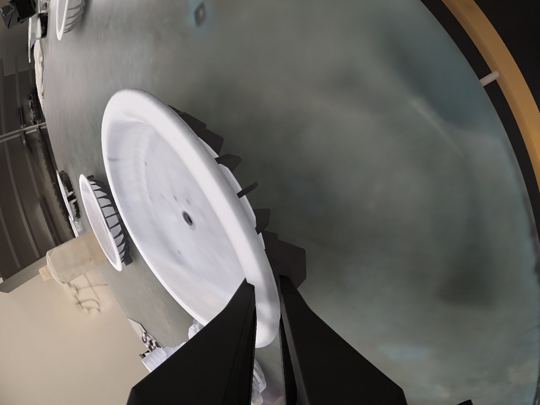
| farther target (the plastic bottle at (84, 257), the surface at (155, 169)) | The plastic bottle at (84, 257) |
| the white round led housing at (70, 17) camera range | 8.1 inches |
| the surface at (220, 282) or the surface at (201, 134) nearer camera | The surface at (201, 134) |
